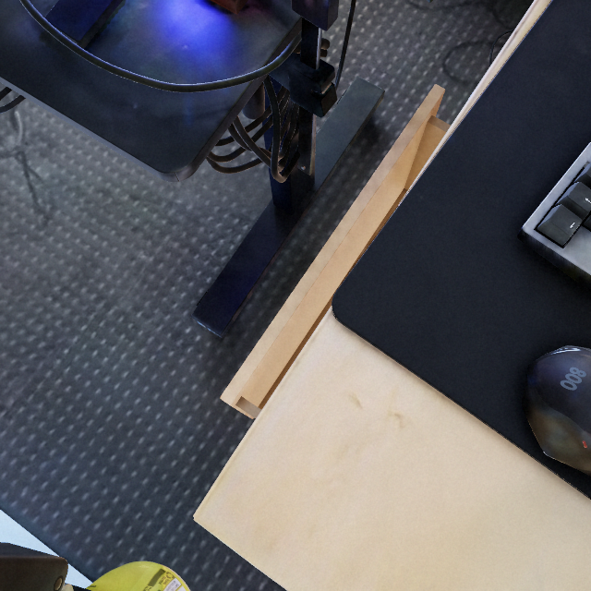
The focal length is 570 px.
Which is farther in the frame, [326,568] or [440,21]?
[440,21]

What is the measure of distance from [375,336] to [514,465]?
4.17 inches

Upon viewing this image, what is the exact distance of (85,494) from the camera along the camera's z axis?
1049 millimetres

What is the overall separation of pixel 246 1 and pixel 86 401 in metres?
0.861

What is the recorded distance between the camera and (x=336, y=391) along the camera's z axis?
1.098 feet

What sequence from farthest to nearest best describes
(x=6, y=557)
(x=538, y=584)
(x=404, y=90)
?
(x=404, y=90)
(x=538, y=584)
(x=6, y=557)

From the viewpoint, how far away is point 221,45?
1.436ft

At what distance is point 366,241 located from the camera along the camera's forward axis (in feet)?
2.392

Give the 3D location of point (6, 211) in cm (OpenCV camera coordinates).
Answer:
(-61.3, -17.7, 120.7)

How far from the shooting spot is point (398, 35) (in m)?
1.301

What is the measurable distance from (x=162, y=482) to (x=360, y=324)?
831 mm

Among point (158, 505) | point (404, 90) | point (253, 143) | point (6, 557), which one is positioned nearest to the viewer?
point (6, 557)

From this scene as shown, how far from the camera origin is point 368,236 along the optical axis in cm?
72.8

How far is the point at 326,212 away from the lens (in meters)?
1.187

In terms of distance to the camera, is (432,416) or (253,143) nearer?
(432,416)

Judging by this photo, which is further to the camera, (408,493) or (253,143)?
(253,143)

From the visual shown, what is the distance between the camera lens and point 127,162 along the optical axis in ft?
4.038

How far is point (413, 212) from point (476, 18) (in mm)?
1165

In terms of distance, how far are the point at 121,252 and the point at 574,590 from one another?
3.407ft

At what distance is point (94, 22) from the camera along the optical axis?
1.424 feet

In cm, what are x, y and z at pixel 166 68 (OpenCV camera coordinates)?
(-9.8, -17.2, 43.3)

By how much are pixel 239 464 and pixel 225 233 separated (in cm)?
89.2

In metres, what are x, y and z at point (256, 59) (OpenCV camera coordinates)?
(-0.030, -0.180, 0.434)
